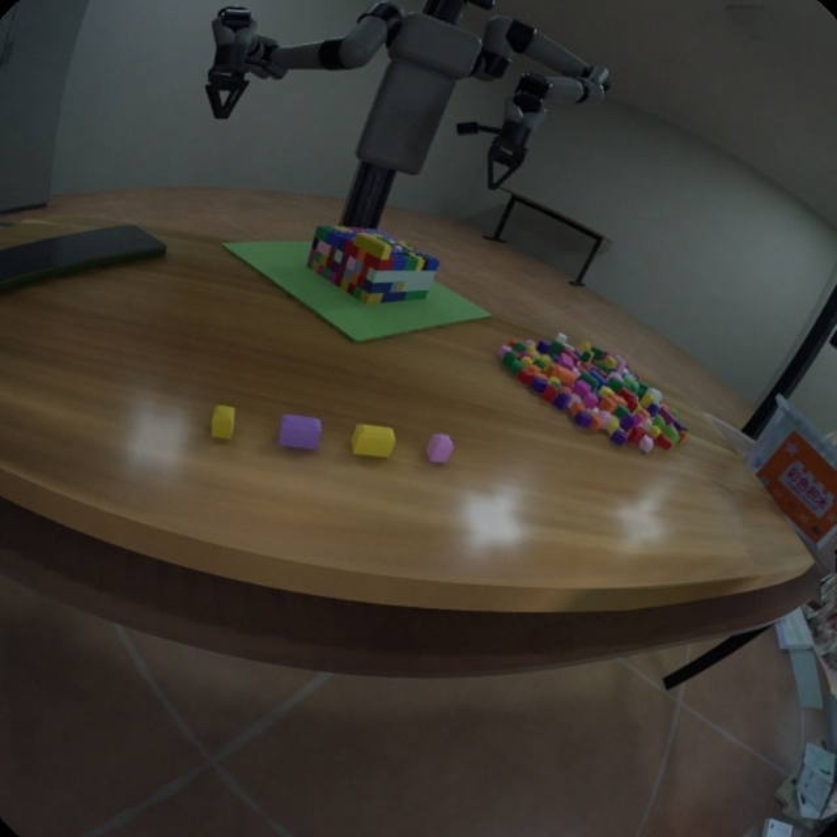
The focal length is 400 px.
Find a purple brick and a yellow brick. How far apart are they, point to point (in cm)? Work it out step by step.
Purple brick: at (310, 434), depth ≈ 15.6 cm
Yellow brick: at (383, 442), depth ≈ 16.8 cm
Gap in the image plane ≈ 2.9 cm
Depth gap = 16.8 - 15.6 = 1.2 cm
Straight-line distance = √(gap in the image plane² + depth gap²) = √(2.9² + 1.2²) = 3.1 cm
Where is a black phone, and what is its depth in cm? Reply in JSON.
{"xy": [13, 273], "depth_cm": 15.7}
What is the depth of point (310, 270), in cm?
32.3
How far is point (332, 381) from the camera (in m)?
0.206
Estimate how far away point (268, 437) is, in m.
0.158
